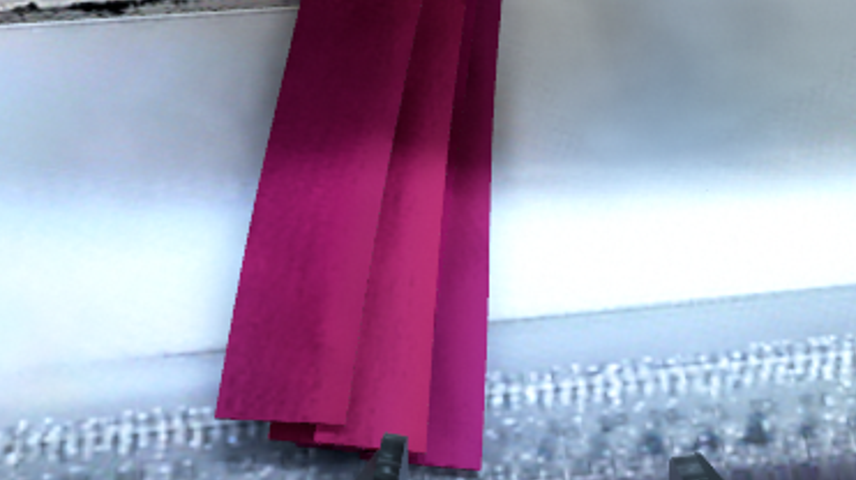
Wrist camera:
> In a straight line, how far is the magenta fabric strips near (x=314, y=231) from the fingertips in mm? Just the number.
100
> Please report the left/right offset of point (x=344, y=109) from the gripper. Measure in mm. Just the number. Count left as positive.
36
> In the camera on the hand, point (x=344, y=109) is how much up or down from the gripper center line in mm? Just the number. Count up as positive.
7
